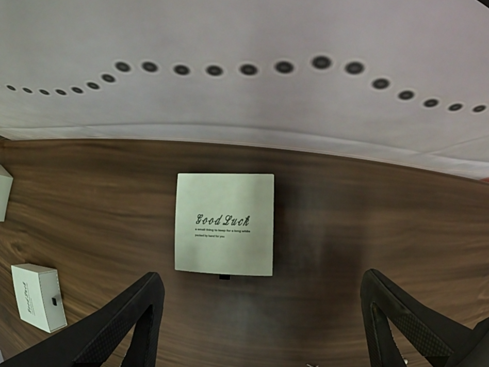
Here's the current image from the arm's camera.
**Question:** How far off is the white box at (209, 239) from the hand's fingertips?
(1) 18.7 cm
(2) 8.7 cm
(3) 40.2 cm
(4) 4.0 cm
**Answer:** (2) 8.7 cm

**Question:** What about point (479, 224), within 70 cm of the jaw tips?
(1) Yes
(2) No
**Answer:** (1) Yes

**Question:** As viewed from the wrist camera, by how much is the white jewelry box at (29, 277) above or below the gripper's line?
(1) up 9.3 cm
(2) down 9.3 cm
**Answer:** (2) down 9.3 cm

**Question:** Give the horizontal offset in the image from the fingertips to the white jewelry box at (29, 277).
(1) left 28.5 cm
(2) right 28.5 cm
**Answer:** (1) left 28.5 cm

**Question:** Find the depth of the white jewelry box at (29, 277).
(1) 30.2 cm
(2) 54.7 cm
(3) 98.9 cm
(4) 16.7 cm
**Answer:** (4) 16.7 cm

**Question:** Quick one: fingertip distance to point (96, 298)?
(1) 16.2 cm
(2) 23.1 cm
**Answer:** (2) 23.1 cm

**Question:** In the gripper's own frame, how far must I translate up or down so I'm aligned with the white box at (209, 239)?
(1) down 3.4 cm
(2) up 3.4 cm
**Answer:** (1) down 3.4 cm

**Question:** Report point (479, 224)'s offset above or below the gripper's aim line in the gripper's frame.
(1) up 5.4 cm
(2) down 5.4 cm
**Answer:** (2) down 5.4 cm

